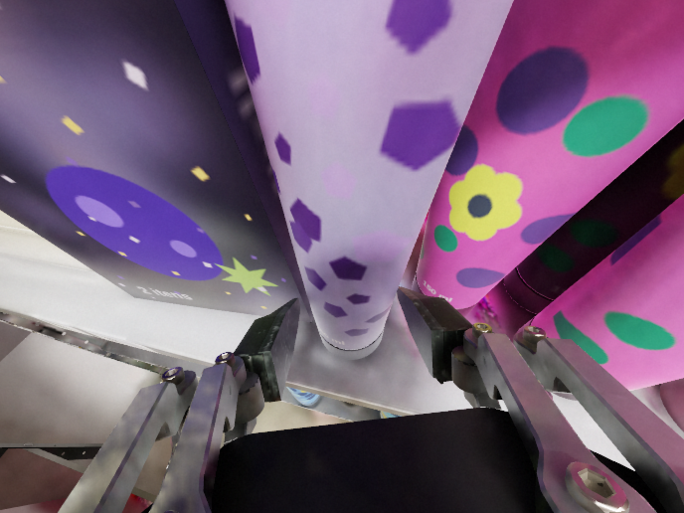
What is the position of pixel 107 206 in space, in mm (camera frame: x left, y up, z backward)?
(114, 25, -114)

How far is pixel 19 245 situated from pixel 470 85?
0.365 m

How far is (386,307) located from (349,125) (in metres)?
0.085

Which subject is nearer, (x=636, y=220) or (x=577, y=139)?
(x=577, y=139)

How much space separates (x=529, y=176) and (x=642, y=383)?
10.9 cm

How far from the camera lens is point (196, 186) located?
9.3cm

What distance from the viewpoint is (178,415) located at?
0.197 ft

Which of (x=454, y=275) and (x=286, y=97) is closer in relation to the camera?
(x=286, y=97)

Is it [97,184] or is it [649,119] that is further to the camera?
[97,184]

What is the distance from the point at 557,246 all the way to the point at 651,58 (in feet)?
0.335

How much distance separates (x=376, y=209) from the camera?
0.064 m

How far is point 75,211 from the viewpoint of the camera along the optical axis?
12.2 cm

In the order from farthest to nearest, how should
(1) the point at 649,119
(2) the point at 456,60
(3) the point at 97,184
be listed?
(3) the point at 97,184 > (1) the point at 649,119 > (2) the point at 456,60

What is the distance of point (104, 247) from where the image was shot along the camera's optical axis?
0.480 ft

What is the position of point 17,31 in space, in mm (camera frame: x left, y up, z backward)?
(85, 59, -60)

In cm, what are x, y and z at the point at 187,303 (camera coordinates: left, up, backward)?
(13.0, -3.9, -19.9)

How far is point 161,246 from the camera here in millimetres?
134

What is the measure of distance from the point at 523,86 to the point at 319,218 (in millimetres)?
81

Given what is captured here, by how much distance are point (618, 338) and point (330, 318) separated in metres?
0.122

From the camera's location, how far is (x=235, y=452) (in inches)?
1.81

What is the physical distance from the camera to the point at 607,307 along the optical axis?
9.6 cm

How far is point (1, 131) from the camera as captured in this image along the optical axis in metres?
0.088

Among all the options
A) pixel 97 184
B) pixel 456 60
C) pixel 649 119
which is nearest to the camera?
pixel 456 60
